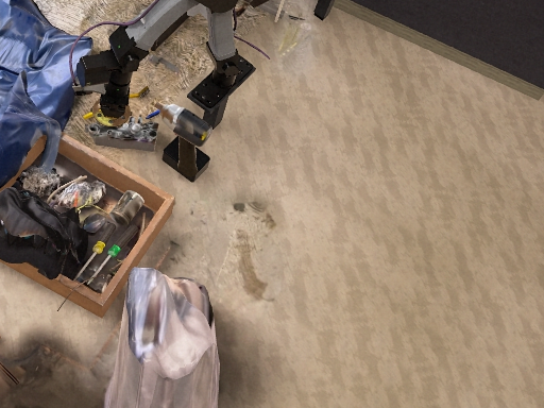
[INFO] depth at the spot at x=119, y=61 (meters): 1.63
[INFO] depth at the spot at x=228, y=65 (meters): 1.82
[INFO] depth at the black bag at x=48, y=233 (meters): 1.66
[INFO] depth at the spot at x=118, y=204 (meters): 1.85
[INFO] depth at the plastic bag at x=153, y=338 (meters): 1.60
